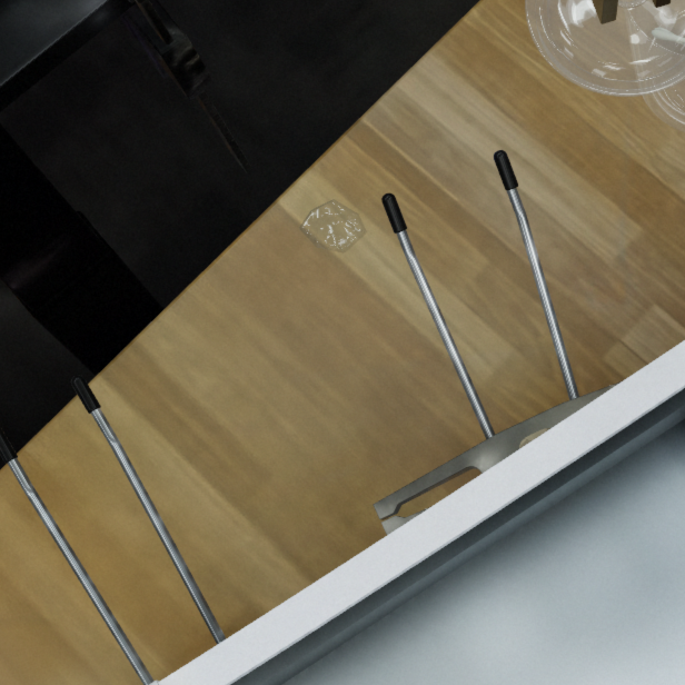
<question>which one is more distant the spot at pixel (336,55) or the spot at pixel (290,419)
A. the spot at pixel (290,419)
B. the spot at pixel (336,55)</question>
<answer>B.</answer>
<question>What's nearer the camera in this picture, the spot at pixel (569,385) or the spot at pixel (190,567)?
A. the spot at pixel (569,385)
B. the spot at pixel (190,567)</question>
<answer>A.</answer>
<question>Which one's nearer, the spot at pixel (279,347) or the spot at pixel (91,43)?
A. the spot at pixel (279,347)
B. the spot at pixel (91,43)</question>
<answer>A.</answer>
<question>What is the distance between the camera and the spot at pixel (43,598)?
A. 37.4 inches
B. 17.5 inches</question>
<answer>A.</answer>
